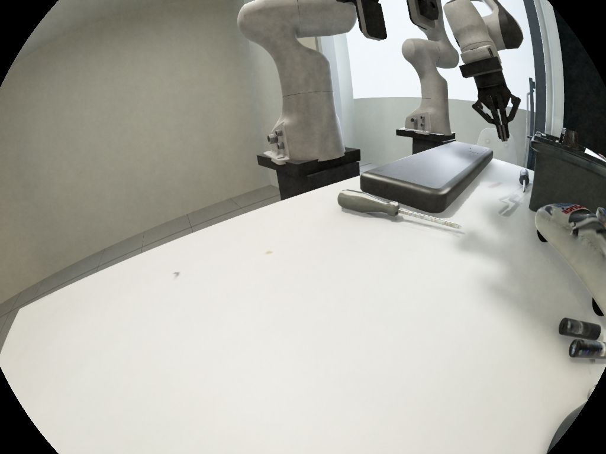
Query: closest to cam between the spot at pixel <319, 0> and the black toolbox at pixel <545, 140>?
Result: the black toolbox at pixel <545, 140>
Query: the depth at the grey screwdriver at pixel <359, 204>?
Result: 25.8 cm
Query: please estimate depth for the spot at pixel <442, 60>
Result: 58.3 cm
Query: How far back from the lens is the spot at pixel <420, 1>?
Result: 8.2 cm
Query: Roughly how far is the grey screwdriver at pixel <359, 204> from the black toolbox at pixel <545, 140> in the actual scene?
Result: 28.7 cm
